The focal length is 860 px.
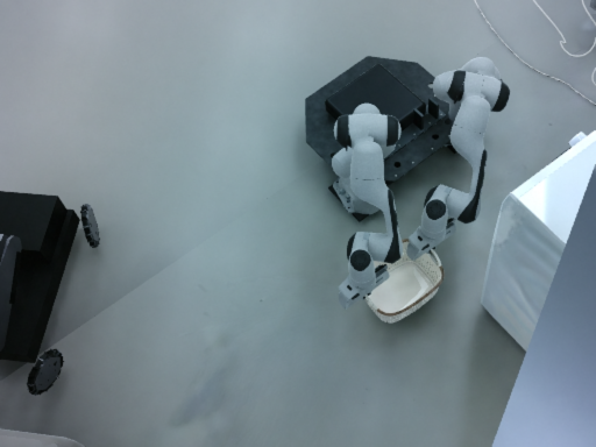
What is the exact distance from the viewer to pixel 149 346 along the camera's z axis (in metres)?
3.266

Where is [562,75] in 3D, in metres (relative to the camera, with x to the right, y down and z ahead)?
(1.142, -0.640, 3.698)

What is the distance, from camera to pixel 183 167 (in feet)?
12.005

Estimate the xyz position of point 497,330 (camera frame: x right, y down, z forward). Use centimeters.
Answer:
(73.6, 39.3, 316.0)

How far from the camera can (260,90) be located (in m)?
3.822

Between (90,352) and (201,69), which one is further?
(201,69)

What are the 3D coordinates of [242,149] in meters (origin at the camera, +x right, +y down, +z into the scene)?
(-0.237, -0.317, 3.673)

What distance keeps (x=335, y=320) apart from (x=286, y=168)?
2.381ft

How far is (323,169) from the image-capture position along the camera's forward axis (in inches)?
141.05

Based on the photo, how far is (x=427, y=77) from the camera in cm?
356.4

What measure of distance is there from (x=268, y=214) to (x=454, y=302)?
0.830 metres

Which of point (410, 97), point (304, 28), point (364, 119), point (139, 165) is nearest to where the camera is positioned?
point (364, 119)

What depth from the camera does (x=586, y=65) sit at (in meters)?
3.710

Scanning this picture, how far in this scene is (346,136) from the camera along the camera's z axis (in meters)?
2.795

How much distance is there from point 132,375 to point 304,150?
117.1 centimetres

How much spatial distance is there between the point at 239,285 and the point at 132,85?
1160mm

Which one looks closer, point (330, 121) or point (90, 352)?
point (90, 352)

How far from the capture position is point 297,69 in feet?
12.665

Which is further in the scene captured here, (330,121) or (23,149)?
(23,149)

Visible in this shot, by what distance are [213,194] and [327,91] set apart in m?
0.643

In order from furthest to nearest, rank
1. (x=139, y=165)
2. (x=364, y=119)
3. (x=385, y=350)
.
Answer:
(x=139, y=165), (x=385, y=350), (x=364, y=119)

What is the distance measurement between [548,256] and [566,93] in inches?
54.63

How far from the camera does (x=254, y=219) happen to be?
11.471ft
